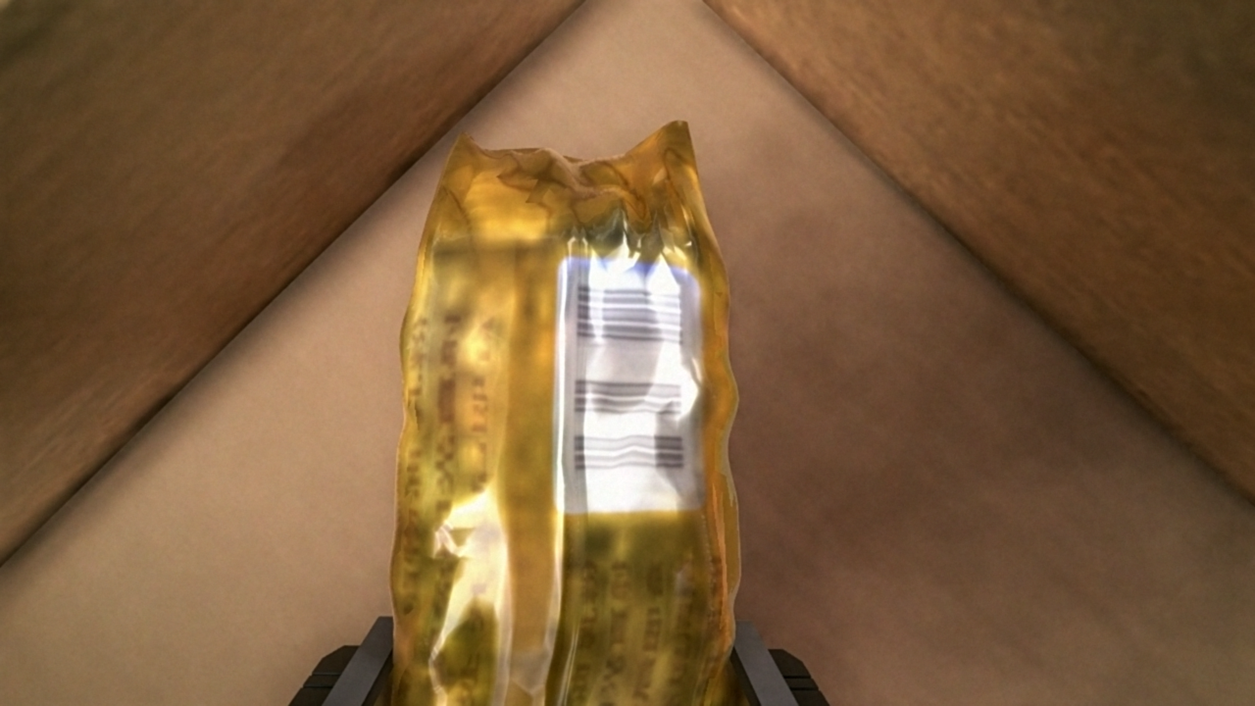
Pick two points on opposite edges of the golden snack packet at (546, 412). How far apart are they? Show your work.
Physical span ≈ 4.9 cm
Edges: (403, 412), (736, 412)
Span in the image = 736 - 403 = 333 px
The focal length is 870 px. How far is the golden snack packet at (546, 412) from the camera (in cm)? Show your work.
Depth = focal length · physical span / span in the image = 870 · 4.9 / 333 = 12.8 cm
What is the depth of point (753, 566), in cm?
20.5
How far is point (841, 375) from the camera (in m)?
0.21
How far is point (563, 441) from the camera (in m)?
0.12
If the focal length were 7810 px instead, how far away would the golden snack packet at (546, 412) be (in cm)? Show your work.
Depth = focal length · physical span / span in the image = 7810 · 4.9 / 333 = 114.9 cm
